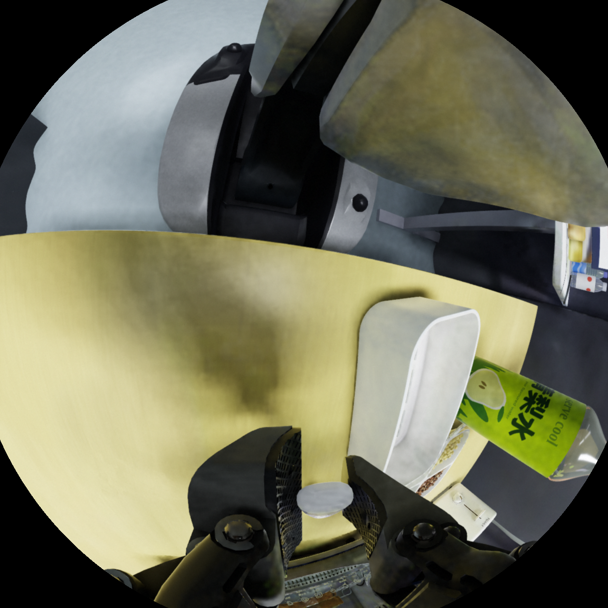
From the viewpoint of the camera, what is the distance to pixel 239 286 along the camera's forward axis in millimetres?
110

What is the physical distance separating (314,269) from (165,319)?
0.268 ft

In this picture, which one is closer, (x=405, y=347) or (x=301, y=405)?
(x=405, y=347)

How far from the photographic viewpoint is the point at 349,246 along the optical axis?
1.969 ft

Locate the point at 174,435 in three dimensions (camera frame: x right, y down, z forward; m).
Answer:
(-0.081, 0.082, 0.111)

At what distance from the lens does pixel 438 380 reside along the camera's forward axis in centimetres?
15.2

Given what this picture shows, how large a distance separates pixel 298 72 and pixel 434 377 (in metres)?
0.248

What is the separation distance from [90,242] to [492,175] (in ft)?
0.619

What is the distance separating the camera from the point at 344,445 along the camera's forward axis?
16.2 cm

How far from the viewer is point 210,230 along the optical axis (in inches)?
18.37

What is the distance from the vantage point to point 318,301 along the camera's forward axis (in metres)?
0.127

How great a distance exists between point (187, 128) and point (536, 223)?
1003mm

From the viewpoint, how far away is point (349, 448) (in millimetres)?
159

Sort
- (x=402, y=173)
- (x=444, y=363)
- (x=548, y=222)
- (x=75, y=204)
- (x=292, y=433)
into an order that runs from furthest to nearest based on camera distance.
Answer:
1. (x=75, y=204)
2. (x=548, y=222)
3. (x=444, y=363)
4. (x=402, y=173)
5. (x=292, y=433)

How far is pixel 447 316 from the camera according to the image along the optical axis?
100 mm

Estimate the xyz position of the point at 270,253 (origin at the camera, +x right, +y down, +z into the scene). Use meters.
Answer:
(-0.016, -0.025, 0.112)

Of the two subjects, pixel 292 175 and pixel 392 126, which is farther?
pixel 292 175
